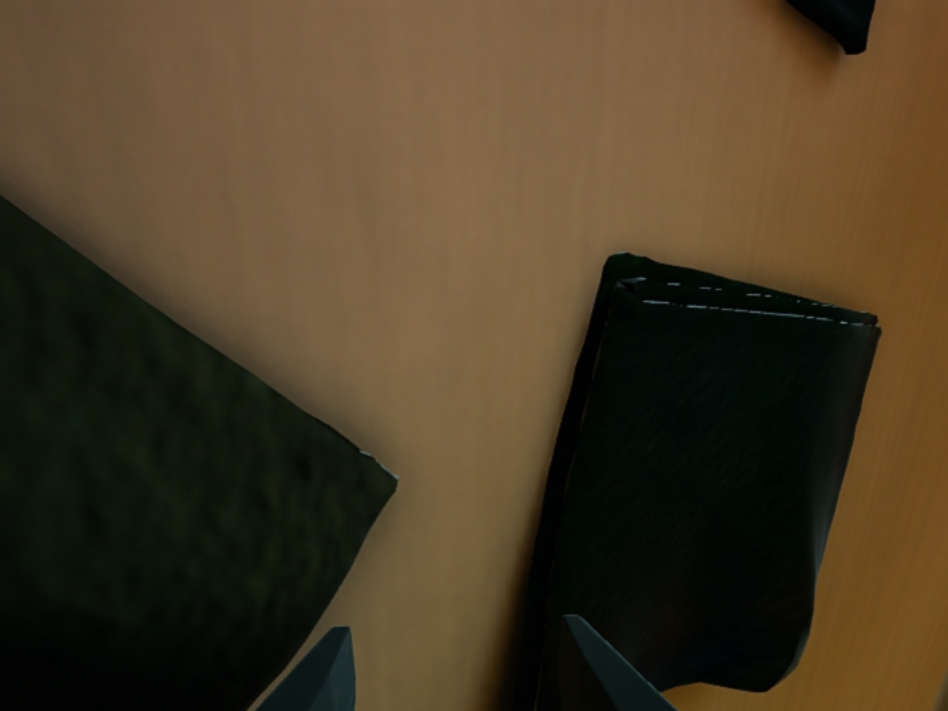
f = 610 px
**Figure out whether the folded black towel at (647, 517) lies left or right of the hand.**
right

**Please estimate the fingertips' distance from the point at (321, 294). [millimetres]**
68

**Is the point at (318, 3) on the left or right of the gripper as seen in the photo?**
left

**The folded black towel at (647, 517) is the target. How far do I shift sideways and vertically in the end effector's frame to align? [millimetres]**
right: 55, then down: 19

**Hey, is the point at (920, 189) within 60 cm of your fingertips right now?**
yes

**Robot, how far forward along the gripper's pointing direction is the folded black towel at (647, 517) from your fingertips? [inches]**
2.6

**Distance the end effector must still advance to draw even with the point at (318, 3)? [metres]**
0.035

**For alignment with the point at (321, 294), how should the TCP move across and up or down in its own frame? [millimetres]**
left: 24, then up: 54

